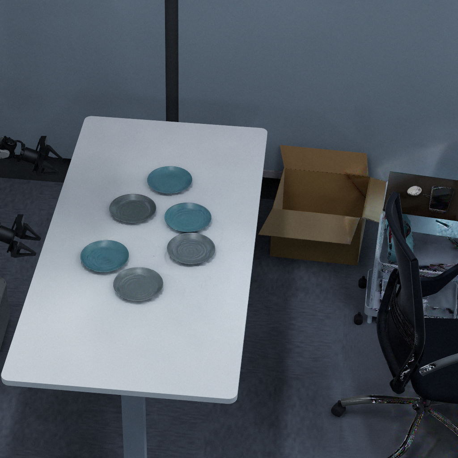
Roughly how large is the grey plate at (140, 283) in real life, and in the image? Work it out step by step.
Physical size ≈ 18.2 cm
Edge pixels: (113, 284), (163, 284)
Size in the image = 163 − 113 = 50 px
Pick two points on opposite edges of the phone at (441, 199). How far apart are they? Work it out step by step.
Physical size ≈ 8.5 cm
Edge pixels: (430, 198), (450, 201)
Size in the image = √((450 − 430)² + (201 − 198)²) = 20 px
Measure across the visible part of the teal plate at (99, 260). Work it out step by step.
Physical size ≈ 18.0 cm
Edge pixels: (80, 256), (128, 256)
Size in the image = 128 − 80 = 48 px
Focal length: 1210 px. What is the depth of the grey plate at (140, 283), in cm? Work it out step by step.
Distance = focal length × physical size / size in the image = 1210 × 18.2 / 50 = 440.4 cm
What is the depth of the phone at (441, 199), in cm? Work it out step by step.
Distance = focal length × physical size / size in the image = 1210 × 8.5 / 20 = 514.2 cm
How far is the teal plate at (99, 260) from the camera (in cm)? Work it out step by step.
Distance = focal length × physical size / size in the image = 1210 × 18.0 / 48 = 453.8 cm
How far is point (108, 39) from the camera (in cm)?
553.0
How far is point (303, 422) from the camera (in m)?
4.934
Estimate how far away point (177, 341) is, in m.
4.209
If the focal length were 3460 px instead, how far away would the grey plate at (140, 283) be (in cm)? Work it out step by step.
Distance = focal length × physical size / size in the image = 3460 × 18.2 / 50 = 1259.4 cm
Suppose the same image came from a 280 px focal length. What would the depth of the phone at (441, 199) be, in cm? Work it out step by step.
Distance = focal length × physical size / size in the image = 280 × 8.5 / 20 = 119.0 cm
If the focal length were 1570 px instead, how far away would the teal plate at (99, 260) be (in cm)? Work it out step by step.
Distance = focal length × physical size / size in the image = 1570 × 18.0 / 48 = 588.8 cm
